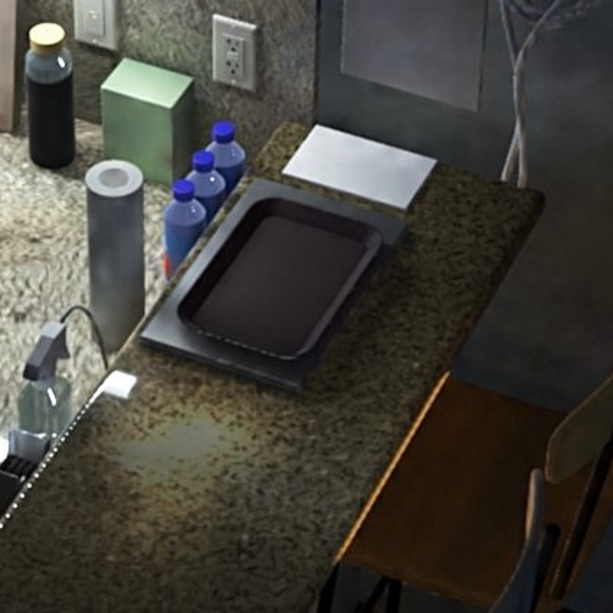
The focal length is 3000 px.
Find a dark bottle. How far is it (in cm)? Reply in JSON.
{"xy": [55, 87], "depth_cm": 433.8}
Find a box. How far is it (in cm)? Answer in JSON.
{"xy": [163, 143], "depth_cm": 436.4}
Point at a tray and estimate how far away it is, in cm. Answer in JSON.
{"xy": [261, 272], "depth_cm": 406.8}
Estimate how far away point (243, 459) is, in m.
3.840
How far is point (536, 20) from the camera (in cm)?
404.7
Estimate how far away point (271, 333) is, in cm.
398.0
